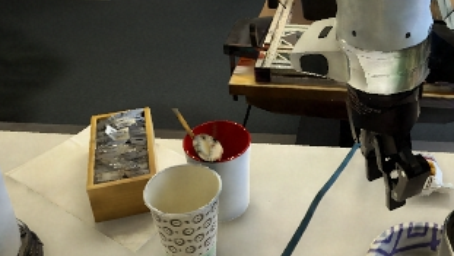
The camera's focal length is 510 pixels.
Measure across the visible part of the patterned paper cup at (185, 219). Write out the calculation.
Physical size ≈ 7.2 cm
Edge pixels: (153, 219), (217, 219)
Size in the image = 217 − 153 = 64 px
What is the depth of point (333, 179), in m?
0.649
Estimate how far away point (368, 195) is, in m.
0.751
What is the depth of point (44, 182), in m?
0.770
